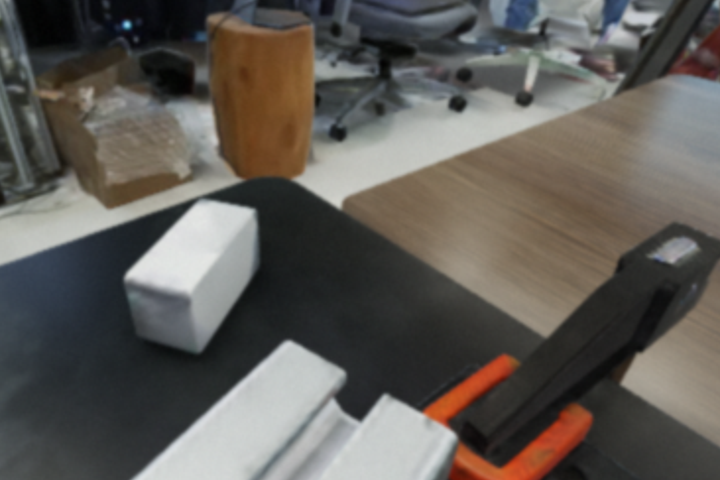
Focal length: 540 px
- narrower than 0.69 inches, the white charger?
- No
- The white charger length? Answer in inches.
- 2.2 inches
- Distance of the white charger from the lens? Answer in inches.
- 6.4 inches
